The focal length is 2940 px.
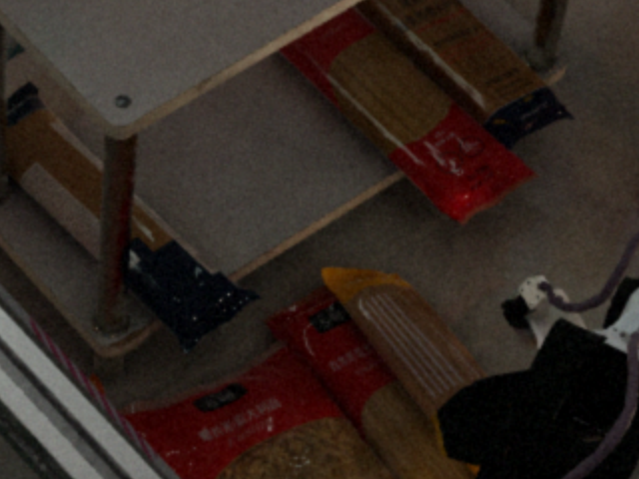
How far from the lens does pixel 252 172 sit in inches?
95.11

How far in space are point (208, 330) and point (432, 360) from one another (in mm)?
182

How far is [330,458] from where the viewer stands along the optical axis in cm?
228.8

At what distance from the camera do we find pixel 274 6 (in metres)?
2.155

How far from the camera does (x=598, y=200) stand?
98.86 inches

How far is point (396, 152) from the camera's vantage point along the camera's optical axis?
2416mm

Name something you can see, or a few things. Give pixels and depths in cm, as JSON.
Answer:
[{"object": "yellow spaghetti bag", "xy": [404, 322], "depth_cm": 235.9}, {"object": "red spaghetti bag", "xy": [446, 168], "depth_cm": 240.3}]

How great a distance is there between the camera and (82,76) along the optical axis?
2102mm

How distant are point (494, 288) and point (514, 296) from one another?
207mm

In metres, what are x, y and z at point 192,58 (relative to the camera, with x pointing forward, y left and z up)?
(2.120, 0.092, 0.130)

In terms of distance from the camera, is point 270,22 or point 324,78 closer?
point 270,22

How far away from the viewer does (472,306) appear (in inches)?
95.91

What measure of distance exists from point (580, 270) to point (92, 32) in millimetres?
541

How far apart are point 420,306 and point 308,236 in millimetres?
125

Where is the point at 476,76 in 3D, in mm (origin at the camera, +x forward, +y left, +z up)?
(2456, -131, 136)

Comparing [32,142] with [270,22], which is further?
[32,142]

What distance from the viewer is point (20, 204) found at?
2378 mm
